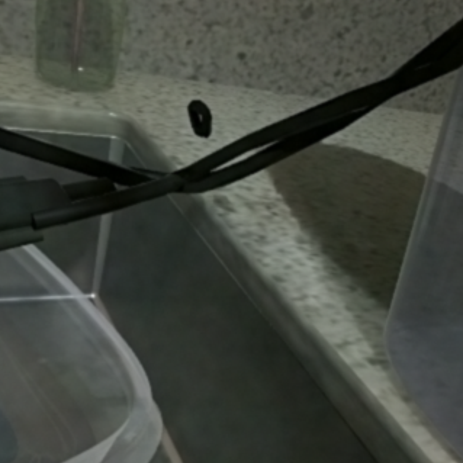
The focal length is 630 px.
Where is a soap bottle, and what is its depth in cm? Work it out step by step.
Location: (76, 29)
Endpoints: (34, 19), (124, 23)
Apparent size = √((124 - 34)² + (23 - 19)²) = 90 px
Physical size ≈ 6.1 cm
Depth = focal length · physical size / apparent size = 630 · 6.1 / 90 = 42.7 cm
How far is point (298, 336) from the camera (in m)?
0.270
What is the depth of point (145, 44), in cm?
53.9
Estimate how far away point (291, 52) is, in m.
0.603
